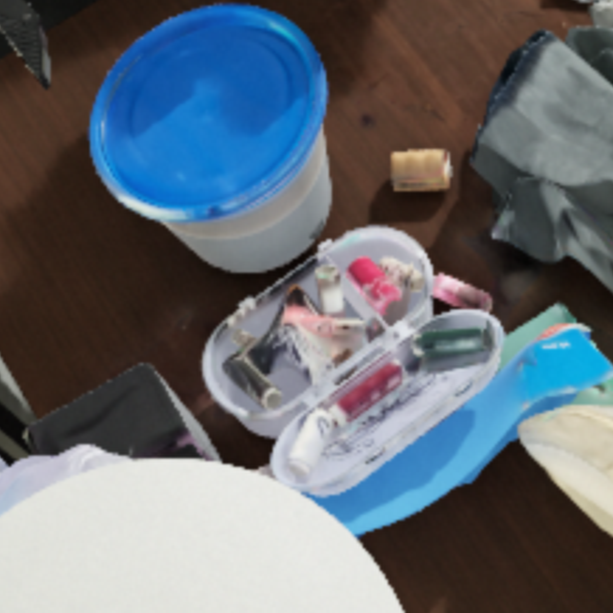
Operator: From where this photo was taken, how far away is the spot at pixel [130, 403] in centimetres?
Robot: About 103.9 centimeters.
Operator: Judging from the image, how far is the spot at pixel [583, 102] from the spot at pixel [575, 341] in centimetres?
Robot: About 20.8 centimeters.
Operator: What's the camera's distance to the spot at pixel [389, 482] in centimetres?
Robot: About 107.6 centimeters.
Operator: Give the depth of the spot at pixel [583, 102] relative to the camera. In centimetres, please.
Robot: About 116.9 centimeters.
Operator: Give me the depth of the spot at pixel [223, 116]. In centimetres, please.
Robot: About 113.8 centimeters.
